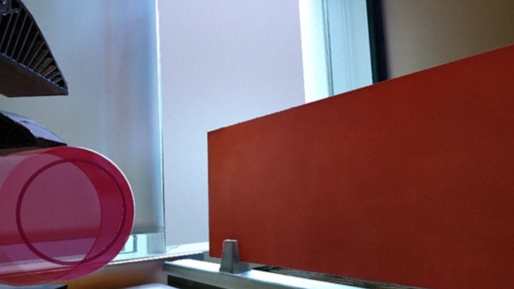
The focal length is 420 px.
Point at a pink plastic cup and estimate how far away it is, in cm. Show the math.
Position in the image: (59, 237)
Edge pixels: (35, 149), (53, 282)
Size in pixels = √((53 − 35)² + (282 − 149)²) = 134 px
Real size ≈ 5.5 cm
Distance from the camera = focal length × real size / size in pixels = 420 × 5.5 / 134 = 17.2 cm
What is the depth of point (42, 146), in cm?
22.1
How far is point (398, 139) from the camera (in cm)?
63.1
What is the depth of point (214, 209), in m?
1.009
